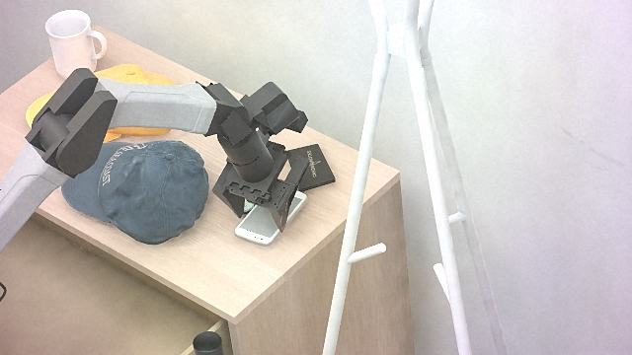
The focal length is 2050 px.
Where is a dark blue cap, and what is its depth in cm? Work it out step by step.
Location: (168, 196)
Edges: (117, 227), (162, 140)
Span in the image = √((162 − 117)² + (227 − 140)²) = 98 px
True span ≈ 16.0 cm
Depth = focal length × true span / span in the image = 2050 × 16.0 / 98 = 334.7 cm
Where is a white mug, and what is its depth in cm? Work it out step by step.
Location: (63, 28)
Edges: (51, 48), (102, 34)
Span in the image = √((102 − 51)² + (48 − 34)²) = 53 px
True span ≈ 9.4 cm
Depth = focal length × true span / span in the image = 2050 × 9.4 / 53 = 363.6 cm
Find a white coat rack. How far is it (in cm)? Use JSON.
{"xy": [420, 65], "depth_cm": 266.5}
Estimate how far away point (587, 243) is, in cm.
319.4
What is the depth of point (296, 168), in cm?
312.6
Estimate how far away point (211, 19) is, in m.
3.54
